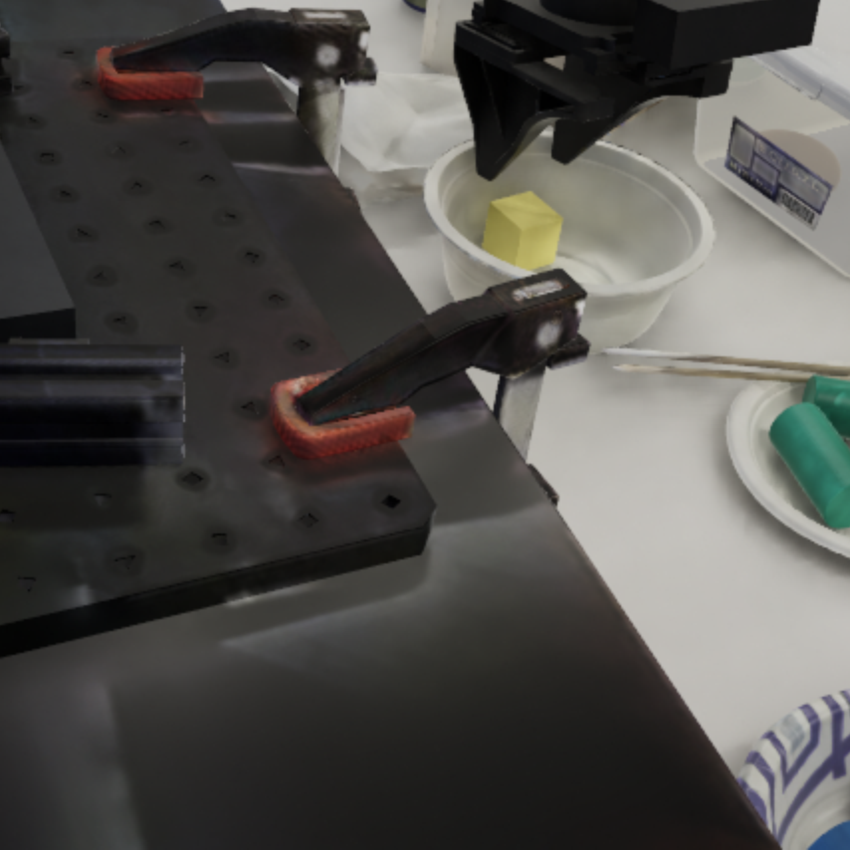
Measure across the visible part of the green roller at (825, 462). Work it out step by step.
Real size: about 2.8 cm
Edge pixels: (798, 483), (847, 447)
Size in the image = sqrt((847 - 798)^2 + (483 - 447)^2) = 61 px
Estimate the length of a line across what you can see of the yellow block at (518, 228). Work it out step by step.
Real size: about 4.1 cm
Edge pixels: (485, 222), (559, 237)
Size in the image = sqrt((559 - 485)^2 + (237 - 222)^2) = 76 px
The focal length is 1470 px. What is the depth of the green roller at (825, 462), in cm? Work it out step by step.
Depth = focal length * real size / size in the image = 1470 * 2.8 / 61 = 67.5 cm
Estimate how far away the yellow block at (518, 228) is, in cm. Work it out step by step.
Depth = focal length * real size / size in the image = 1470 * 4.1 / 76 = 79.3 cm
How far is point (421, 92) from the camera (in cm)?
89.3
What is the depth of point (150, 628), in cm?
39.1
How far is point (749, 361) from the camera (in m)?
0.750
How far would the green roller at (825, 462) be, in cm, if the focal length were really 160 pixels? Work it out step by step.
Depth = focal length * real size / size in the image = 160 * 2.8 / 61 = 7.3 cm
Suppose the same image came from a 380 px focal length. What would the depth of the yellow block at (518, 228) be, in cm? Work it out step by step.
Depth = focal length * real size / size in the image = 380 * 4.1 / 76 = 20.5 cm
